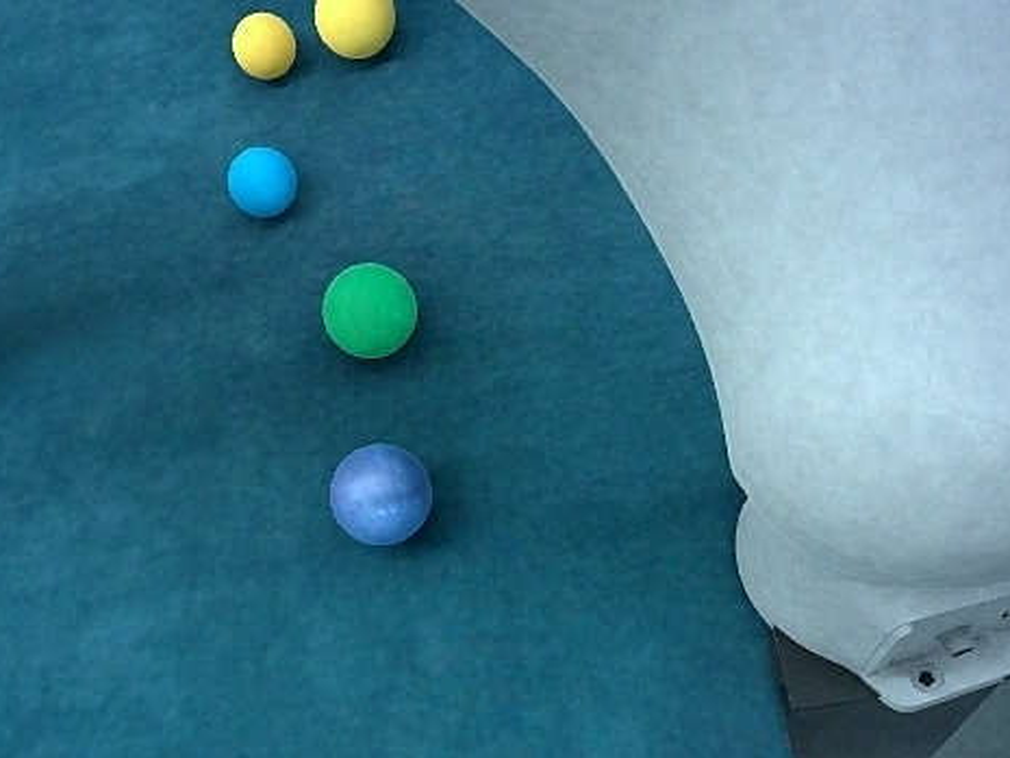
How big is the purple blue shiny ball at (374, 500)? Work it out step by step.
True span ~ 6.1 cm
Opposite edges: (345, 530), (416, 459)
Span in the image = sqrt((416 - 345)**2 + (530 - 459)**2) = 100 px
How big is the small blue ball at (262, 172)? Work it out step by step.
True span ~ 4.9 cm
Opposite edges: (262, 147), (262, 216)
Span in the image = 216 - 147 = 69 px
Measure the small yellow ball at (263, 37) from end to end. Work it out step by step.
True span ~ 4.8 cm
Opposite edges: (263, 13), (263, 77)
Span in the image = 77 - 13 = 64 px
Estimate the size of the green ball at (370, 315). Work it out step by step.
True span ~ 6.2 cm
Opposite edges: (370, 263), (370, 358)
Span in the image = 358 - 263 = 95 px
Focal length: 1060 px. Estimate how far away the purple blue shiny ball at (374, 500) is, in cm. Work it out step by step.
Depth = focal length * true span / span in the image = 1060 * 6.1 / 100 = 64.7 cm
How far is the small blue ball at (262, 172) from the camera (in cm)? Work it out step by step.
Depth = focal length * true span / span in the image = 1060 * 4.9 / 69 = 75.3 cm
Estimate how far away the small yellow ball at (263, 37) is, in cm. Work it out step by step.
Depth = focal length * true span / span in the image = 1060 * 4.8 / 64 = 79.5 cm
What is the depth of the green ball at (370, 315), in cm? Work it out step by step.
Depth = focal length * true span / span in the image = 1060 * 6.2 / 95 = 69.2 cm
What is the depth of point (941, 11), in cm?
21.4
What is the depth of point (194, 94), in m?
0.88
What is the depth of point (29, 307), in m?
0.83
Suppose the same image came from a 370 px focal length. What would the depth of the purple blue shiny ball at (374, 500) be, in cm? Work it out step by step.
Depth = focal length * true span / span in the image = 370 * 6.1 / 100 = 22.6 cm
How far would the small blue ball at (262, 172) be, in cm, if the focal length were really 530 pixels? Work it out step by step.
Depth = focal length * true span / span in the image = 530 * 4.9 / 69 = 37.6 cm
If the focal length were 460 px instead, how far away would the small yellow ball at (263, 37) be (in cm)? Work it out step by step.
Depth = focal length * true span / span in the image = 460 * 4.8 / 64 = 34.5 cm
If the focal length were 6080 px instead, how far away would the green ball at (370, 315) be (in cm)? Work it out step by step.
Depth = focal length * true span / span in the image = 6080 * 6.2 / 95 = 396.8 cm
